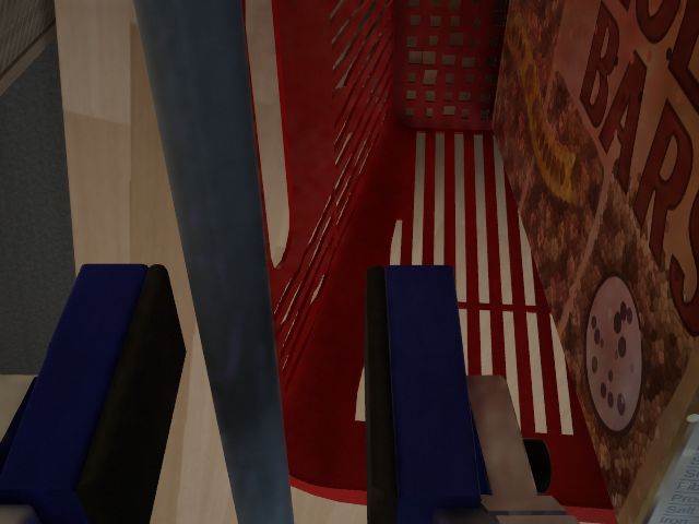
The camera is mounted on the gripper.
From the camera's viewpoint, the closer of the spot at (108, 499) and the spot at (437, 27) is the spot at (108, 499).
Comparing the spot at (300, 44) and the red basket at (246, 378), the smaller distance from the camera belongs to the red basket at (246, 378).
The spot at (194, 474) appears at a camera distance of 45.2 cm.
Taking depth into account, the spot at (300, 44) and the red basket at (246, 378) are 8.7 cm apart.
